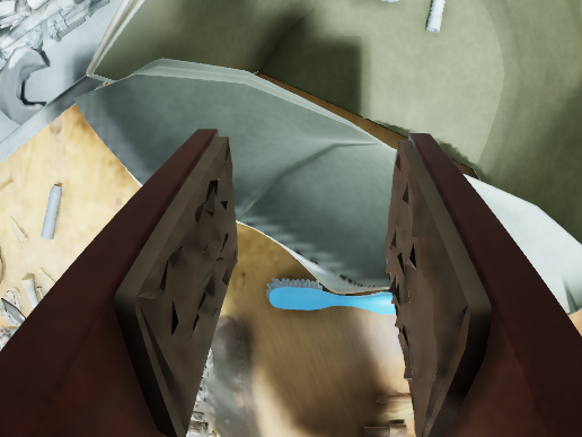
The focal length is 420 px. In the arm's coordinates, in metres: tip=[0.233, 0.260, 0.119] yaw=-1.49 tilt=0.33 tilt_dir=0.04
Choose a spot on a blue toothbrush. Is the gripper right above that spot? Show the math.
Blue toothbrush: pixel (297, 297)
Where the gripper would land: (313, 165)
Offset right in the picture ≈ -0.009 m
Offset up in the picture ≈ -0.093 m
Picture right, in the arm's axes = (cos(yaw), sin(yaw)) = (cos(-1.49), sin(-1.49)) = (0.081, -0.997)
Picture up, in the arm's axes = (-sin(yaw), cos(yaw)) = (0.997, 0.081)
Move = offset right × picture right + offset up × picture up = -0.009 × (0.081, -0.997) + (-0.093) × (0.997, 0.081) = (-0.093, 0.001) m
New position = tip + move = (0.233, 0.260) + (-0.093, 0.001) = (0.140, 0.261) m
Length of the move = √((-0.093)² + 0.001²) = 0.093 m
Lined up (within 0.02 m)? 0.093 ≥ 0.02, so no
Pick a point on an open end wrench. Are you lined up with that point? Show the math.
Open end wrench: pixel (7, 86)
Where the gripper would land: (313, 165)
Offset right in the picture ≈ -0.218 m
Offset up in the picture ≈ 0.043 m
Picture right, in the arm's axes = (cos(yaw), sin(yaw)) = (cos(-1.49), sin(-1.49)) = (0.081, -0.997)
Picture up, in the arm's axes = (-sin(yaw), cos(yaw)) = (0.997, 0.081)
Move = offset right × picture right + offset up × picture up = -0.218 × (0.081, -0.997) + 0.043 × (0.997, 0.081) = (0.025, 0.221) m
New position = tip + move = (0.233, 0.260) + (0.025, 0.221) = (0.258, 0.481) m
Length of the move = √(0.025² + 0.221²) = 0.222 m
Lined up (within 0.02 m)? 0.222 ≥ 0.02, so no
